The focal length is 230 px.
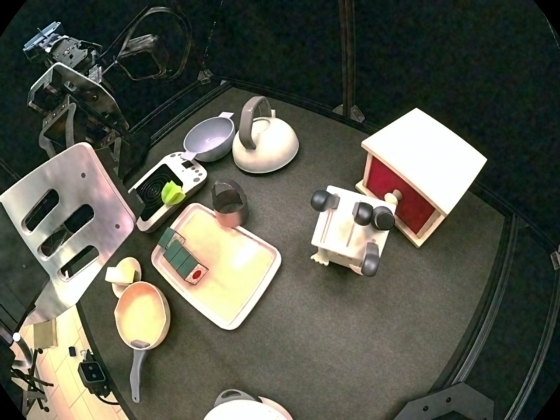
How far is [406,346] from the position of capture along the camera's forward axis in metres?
0.237

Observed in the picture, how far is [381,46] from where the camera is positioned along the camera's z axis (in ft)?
0.945

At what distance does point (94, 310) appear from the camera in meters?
0.337

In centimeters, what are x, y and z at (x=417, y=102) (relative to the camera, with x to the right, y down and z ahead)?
(24.7, -19.3, 32.3)

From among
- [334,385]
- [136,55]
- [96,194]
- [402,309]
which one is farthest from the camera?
[402,309]

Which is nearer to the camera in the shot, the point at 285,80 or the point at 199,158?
the point at 199,158

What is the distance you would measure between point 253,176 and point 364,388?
40.4 cm

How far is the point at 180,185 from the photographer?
1.358 feet

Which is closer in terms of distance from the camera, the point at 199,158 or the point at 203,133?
the point at 199,158

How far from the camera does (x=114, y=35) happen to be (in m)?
0.414

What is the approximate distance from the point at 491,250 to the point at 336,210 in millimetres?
322

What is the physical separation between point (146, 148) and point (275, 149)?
1.302 feet

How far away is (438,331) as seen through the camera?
23.5cm

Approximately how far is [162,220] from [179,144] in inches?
9.74

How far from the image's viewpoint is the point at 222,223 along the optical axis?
36.6 centimetres

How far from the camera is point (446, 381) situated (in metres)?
0.190

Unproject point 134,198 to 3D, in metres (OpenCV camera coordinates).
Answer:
(-0.066, -0.005, 0.089)
